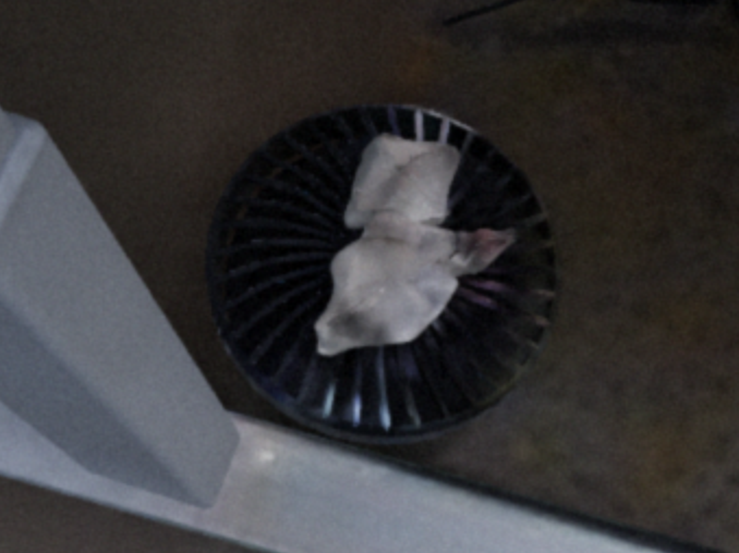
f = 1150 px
Point <68, 384> lies at roughly 45 cm from the camera.
Point <445, 495> lies at roughly 66 cm from the camera.
Point <456, 358> lies at roughly 67 cm from the camera.
Point <423, 534> lies at roughly 65 cm from the camera.
Point <618, 22> lies at roughly 82 cm from the camera.
Point <622, 399> lies at roughly 71 cm from the camera.
